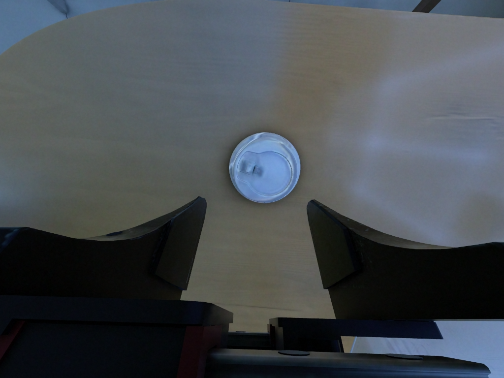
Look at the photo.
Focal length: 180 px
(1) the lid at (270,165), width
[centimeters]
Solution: 7.8
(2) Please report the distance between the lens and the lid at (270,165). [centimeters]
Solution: 18.5
